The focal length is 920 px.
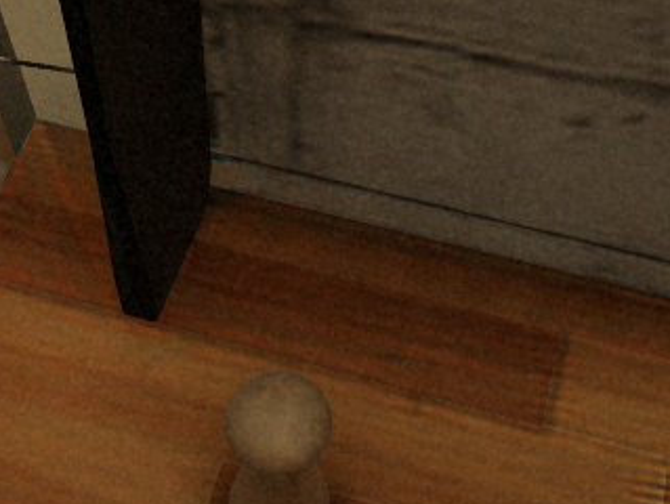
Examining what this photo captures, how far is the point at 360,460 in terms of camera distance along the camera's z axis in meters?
0.22

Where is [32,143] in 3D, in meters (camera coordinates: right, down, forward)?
(-0.089, -0.031, 0.268)

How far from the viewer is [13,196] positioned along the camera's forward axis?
10.14 inches

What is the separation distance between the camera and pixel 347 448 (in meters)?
0.22

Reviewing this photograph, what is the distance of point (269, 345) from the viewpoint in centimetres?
23.6

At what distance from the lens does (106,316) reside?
23.8 centimetres

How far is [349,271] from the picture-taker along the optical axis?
0.25 meters

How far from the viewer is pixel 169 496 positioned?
212 millimetres

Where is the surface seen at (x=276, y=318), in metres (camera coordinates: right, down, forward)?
(-0.016, 0.018, 0.240)

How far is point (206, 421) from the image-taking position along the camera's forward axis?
22.3 cm

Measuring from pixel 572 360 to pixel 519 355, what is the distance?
13 mm

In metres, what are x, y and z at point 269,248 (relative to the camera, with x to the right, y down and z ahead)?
(-0.018, 0.000, 0.252)

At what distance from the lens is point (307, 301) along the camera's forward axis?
24.4 cm
